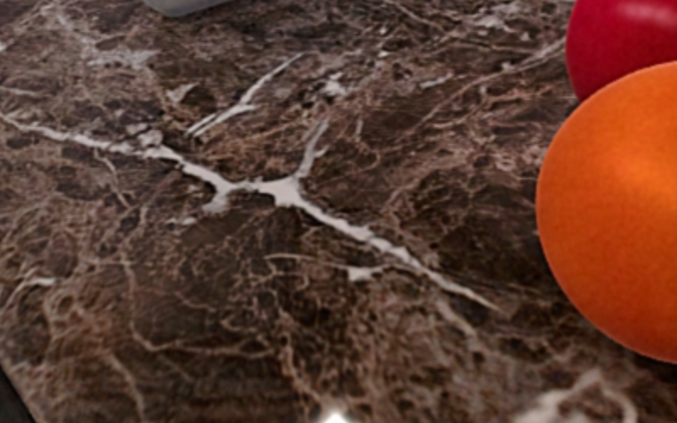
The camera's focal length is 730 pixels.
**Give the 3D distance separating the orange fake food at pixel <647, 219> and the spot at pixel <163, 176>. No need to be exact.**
Just about 21 centimeters.

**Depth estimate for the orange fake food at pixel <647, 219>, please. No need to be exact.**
Close to 15 centimeters.

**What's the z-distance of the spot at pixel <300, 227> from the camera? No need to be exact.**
It's roughly 27 centimeters from the lens.

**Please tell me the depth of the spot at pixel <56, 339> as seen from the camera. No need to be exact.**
It's 26 centimeters away.

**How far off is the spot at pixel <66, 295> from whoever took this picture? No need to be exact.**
Looks like 28 centimeters.

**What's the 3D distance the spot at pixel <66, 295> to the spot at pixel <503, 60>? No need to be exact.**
Around 20 centimeters.

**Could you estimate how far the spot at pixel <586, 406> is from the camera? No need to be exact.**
19 centimeters or so.

